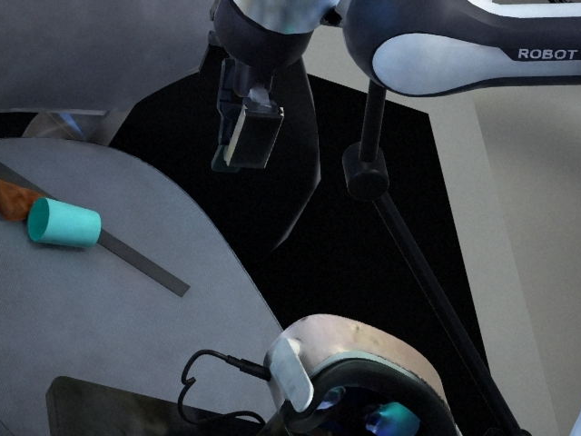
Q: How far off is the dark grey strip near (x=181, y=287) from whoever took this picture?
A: 2.98m
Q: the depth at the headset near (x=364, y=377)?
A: 2.34m
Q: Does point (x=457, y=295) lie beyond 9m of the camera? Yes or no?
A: no
